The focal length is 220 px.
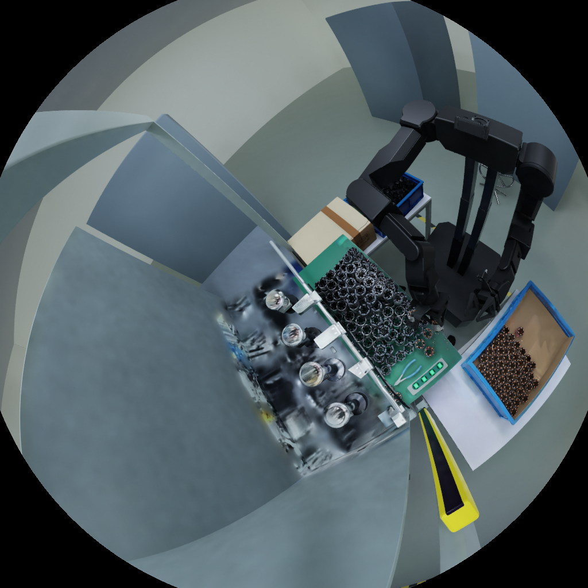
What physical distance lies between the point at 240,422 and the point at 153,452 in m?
0.351

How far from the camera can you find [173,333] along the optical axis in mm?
703

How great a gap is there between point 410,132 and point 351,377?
2.858 ft

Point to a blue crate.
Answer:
(468, 369)

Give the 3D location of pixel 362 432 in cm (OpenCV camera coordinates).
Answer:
(25.3, 51.1, 66.3)

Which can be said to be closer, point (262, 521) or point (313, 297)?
point (262, 521)

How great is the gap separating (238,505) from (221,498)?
0.054 m

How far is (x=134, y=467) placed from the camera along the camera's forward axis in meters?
0.266

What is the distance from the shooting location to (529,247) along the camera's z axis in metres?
0.429

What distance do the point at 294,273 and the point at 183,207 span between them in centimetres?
120.7

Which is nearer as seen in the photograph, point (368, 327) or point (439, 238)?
point (368, 327)

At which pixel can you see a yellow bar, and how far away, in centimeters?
(443, 470), 13.2 centimeters

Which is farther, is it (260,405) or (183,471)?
(260,405)

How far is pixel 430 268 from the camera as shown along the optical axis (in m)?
0.445

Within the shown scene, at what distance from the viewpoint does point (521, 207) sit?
0.385 meters

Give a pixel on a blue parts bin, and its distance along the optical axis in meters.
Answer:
(417, 194), 1.035 meters

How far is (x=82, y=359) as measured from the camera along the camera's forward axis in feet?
1.089

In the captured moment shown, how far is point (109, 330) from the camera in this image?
1.514 ft

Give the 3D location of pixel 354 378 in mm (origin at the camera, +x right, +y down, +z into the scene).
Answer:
(228, 317, 757)

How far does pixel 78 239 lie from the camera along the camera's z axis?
503 millimetres
